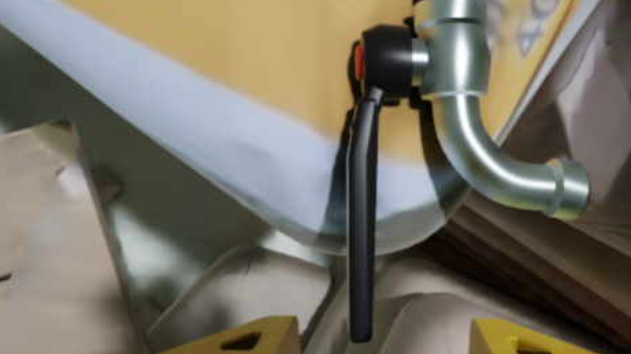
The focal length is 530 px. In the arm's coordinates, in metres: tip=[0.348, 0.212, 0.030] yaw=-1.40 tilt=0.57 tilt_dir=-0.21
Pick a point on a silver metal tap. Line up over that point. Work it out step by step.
Silver metal tap: at (444, 55)
Going straight down, the gripper lands at: (351, 300)
Offset right in the picture ~ 0.022 m
Offset up in the picture ~ 0.058 m
Picture right, in the arm's axes = (cos(yaw), sin(yaw)) = (cos(-1.40), sin(-1.40)) = (0.170, -0.985)
Picture up, in the arm's axes = (-sin(yaw), cos(yaw)) = (0.985, 0.170)
Move = offset right * picture right + offset up * picture up = 0.022 * (0.170, -0.985) + 0.058 * (0.985, 0.170) = (0.061, -0.012) m
Target = tip + move = (0.348, 0.212) + (0.061, -0.012) = (0.409, 0.200) m
Length of the move = sqrt(0.061**2 + (-0.012)**2) = 0.062 m
Lined up before moving (within 0.02 m)? 0.062 >= 0.02, so no
